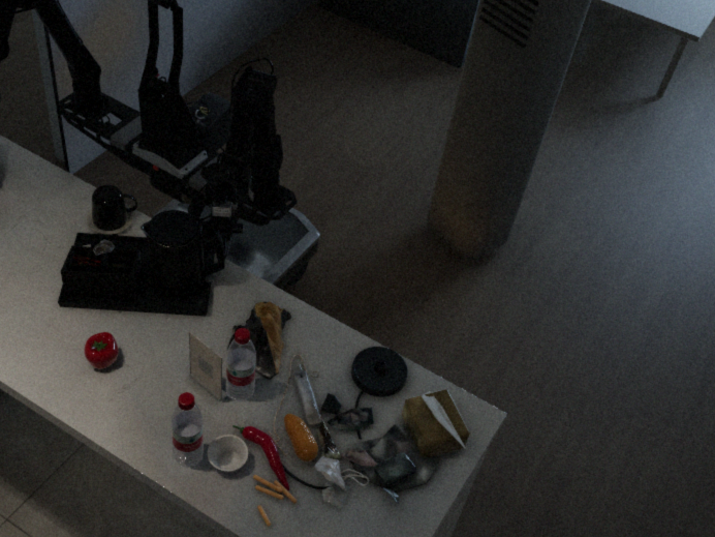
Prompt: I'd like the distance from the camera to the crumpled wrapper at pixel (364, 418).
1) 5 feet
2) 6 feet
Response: 2

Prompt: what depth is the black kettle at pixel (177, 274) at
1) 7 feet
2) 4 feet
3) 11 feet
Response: 1

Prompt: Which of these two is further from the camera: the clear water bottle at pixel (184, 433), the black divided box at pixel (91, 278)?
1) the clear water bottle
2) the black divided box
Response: 2

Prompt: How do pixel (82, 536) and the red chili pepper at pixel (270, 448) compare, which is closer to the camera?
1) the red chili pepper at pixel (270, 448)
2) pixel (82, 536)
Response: 1

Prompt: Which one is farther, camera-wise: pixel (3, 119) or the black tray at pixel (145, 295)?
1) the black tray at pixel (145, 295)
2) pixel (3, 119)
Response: 2

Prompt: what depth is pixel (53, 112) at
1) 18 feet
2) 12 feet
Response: 2

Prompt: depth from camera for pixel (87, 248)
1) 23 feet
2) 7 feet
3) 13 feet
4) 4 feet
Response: 2

